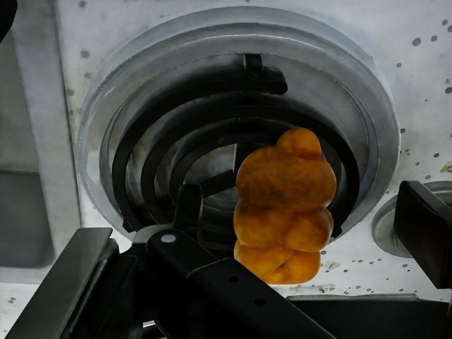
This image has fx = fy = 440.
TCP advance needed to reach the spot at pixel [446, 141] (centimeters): 2
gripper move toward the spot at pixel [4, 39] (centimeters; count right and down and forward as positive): -14, -5, 8
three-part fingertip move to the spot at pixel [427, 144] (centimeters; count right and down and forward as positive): 6, -1, 2
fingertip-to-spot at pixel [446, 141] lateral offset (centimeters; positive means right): 7
